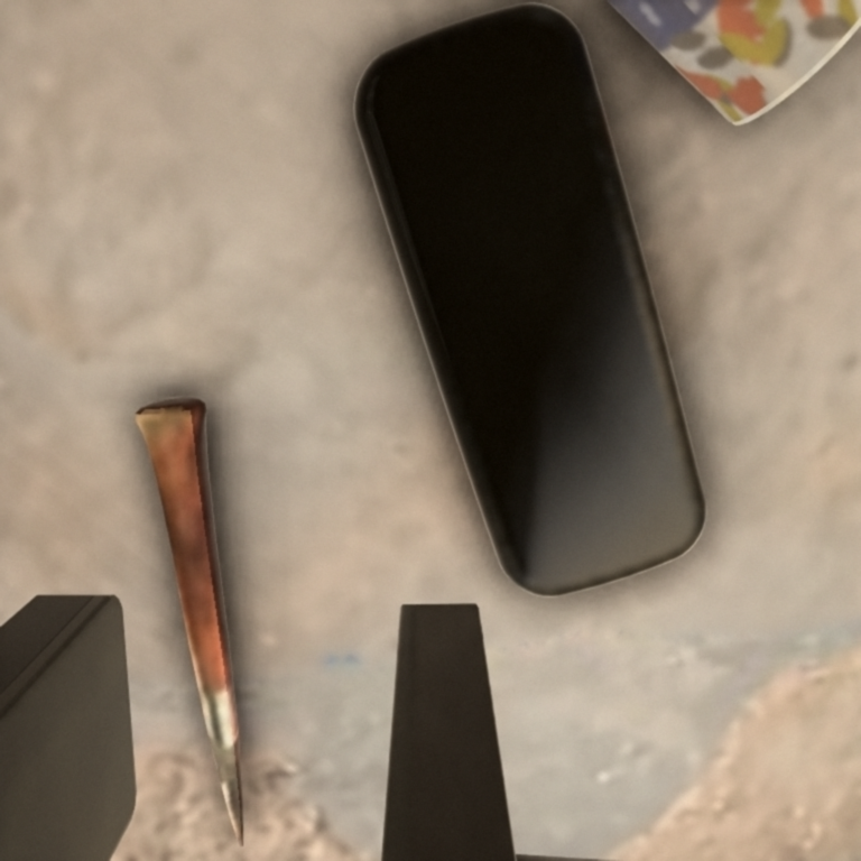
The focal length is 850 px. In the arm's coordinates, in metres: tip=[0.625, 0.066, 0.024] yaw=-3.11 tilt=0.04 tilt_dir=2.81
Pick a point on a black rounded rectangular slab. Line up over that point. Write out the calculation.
Black rounded rectangular slab: pixel (451, 133)
Spot straight below the gripper: (343, 434)
Error right in the picture ~ 0.023 m
Error up in the picture ~ 0.059 m
Picture right, in the arm's axes = (cos(yaw), sin(yaw)) = (cos(-3.11), sin(-3.11)) = (-1.000, -0.032)
Picture up, in the arm's axes = (-sin(yaw), cos(yaw)) = (0.032, -1.000)
Move = error right * picture right + error up * picture up = 0.023 * (-1.000, -0.032) + 0.059 * (0.032, -1.000) = (-0.021, -0.060) m
Goal = tip + move = (0.625, 0.066) + (-0.021, -0.060) = (0.604, 0.006) m
Length of the move = sqrt((-0.021)**2 + (-0.060)**2) = 0.064 m
Lined up before the move (within 0.02 m)? 0.064 >= 0.02, so no
